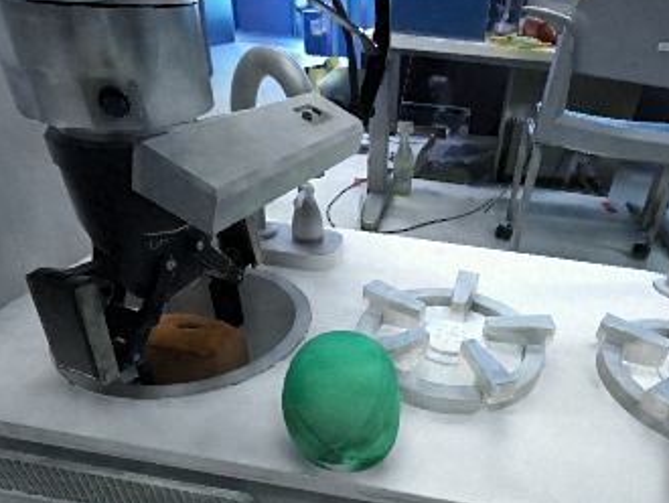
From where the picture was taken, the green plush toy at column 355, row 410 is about 207 mm away.
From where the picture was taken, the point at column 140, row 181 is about 211 mm away.
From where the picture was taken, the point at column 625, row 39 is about 934 mm away.
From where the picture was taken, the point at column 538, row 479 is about 212 mm away.
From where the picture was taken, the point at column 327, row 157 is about 270 mm away.
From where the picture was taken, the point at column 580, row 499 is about 199 mm away.
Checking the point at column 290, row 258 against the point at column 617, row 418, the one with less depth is the point at column 617, row 418.
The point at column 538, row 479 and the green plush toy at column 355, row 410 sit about 105 mm from each other.
